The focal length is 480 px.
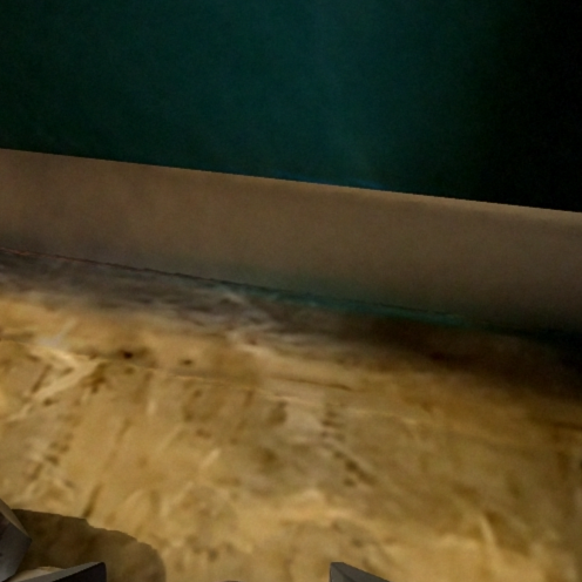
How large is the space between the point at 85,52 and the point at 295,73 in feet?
0.112

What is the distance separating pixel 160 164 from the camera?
10.1 cm

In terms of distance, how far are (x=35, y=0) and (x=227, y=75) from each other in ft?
0.096

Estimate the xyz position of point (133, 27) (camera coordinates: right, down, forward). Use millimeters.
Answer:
(-24, -38, 75)

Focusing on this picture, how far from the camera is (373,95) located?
79 mm

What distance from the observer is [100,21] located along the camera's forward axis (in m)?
0.075

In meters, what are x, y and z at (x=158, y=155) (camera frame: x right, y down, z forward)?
(-0.027, -0.026, 0.099)

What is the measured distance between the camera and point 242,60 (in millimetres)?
77

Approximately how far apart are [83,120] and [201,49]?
0.102 feet

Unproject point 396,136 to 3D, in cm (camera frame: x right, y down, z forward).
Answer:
(1.7, -2.5, 8.5)

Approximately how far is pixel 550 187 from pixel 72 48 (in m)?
0.083

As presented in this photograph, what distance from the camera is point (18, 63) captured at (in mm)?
84

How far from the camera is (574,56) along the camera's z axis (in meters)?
0.069

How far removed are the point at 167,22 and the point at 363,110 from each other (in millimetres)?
32

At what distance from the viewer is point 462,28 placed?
6.8 cm

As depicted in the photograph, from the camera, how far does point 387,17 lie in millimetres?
68

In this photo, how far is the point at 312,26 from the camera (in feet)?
0.232

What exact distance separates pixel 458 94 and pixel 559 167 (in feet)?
0.075
